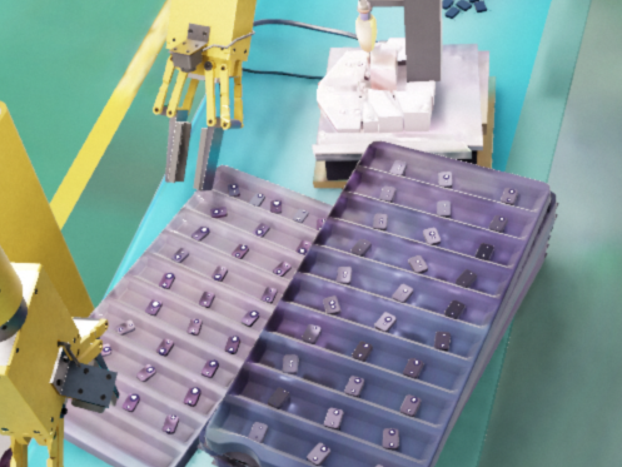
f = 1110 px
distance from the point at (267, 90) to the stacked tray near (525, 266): 48 cm
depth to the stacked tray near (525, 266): 103 cm
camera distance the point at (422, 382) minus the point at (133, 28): -173 cm
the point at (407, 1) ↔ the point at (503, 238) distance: 28 cm
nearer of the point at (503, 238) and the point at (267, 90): the point at (503, 238)
